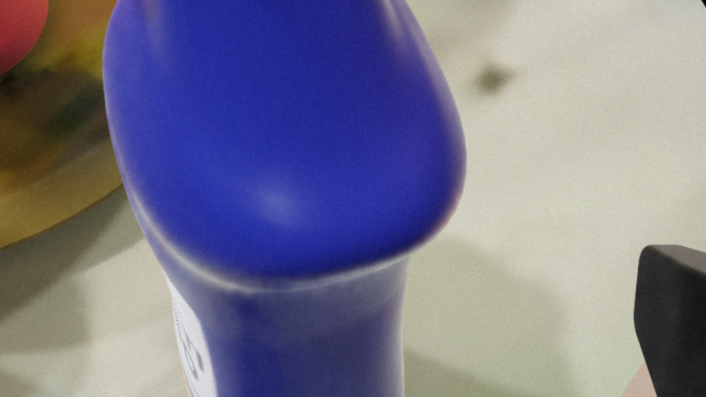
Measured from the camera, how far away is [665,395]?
0.113 metres

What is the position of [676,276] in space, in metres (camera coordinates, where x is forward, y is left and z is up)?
(0.109, -0.034, -0.008)

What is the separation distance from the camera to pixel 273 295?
0.521 ft

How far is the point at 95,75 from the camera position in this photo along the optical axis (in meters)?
0.383

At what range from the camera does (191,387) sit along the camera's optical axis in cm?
24.1

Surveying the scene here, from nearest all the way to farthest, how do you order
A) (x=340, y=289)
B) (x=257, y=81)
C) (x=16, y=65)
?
1. (x=257, y=81)
2. (x=340, y=289)
3. (x=16, y=65)

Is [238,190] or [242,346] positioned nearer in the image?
[238,190]

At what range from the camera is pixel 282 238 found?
129mm

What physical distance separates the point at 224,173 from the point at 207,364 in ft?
0.276

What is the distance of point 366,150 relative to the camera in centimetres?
13.2

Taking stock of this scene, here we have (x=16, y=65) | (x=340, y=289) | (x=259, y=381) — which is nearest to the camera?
(x=340, y=289)

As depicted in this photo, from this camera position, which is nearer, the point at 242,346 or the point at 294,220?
the point at 294,220

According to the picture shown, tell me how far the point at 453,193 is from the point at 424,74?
0.055 ft

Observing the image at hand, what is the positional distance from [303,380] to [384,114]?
3.25 inches

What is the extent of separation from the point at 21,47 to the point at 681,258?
309 mm

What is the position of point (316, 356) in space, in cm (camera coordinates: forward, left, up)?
(19.3, 0.7, -2.9)

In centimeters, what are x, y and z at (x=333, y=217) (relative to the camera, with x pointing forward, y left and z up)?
(13.0, 0.2, -0.2)

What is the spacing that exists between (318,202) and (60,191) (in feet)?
0.724

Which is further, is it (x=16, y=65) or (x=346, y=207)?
(x=16, y=65)

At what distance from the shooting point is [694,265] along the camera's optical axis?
0.108m

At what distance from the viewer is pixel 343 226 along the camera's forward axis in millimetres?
130

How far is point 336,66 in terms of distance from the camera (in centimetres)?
12.9
